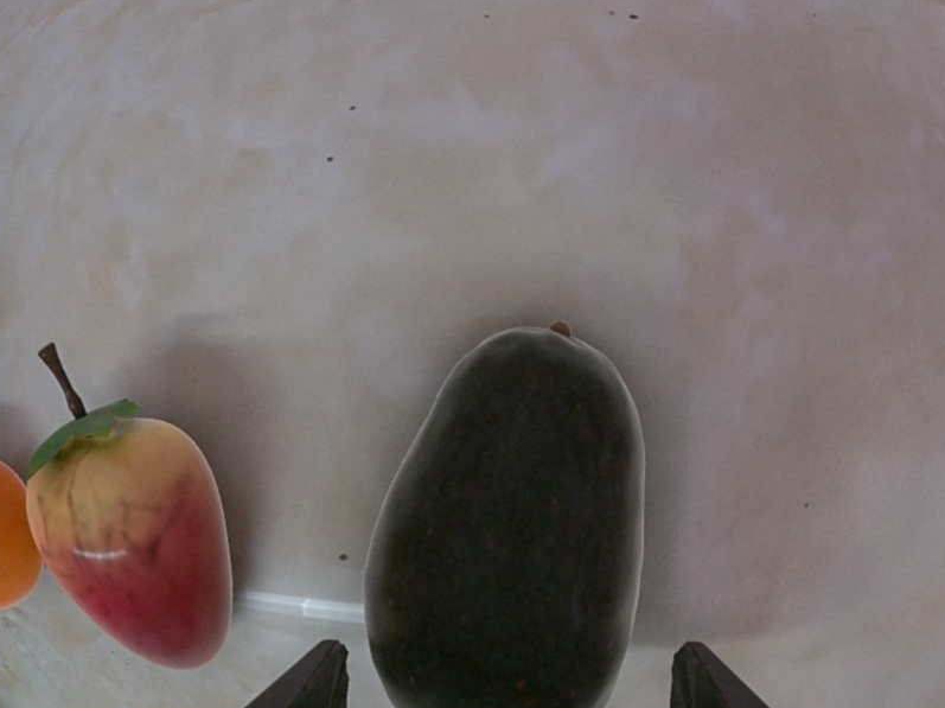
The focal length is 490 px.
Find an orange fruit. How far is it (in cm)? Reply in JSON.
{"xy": [5, 565], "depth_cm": 8.9}
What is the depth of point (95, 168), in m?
0.10
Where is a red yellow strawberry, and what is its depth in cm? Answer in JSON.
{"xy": [115, 480], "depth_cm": 7.1}
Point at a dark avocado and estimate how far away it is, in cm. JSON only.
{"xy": [479, 556], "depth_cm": 6.4}
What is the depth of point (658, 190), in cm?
9.8
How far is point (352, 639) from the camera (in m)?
0.11
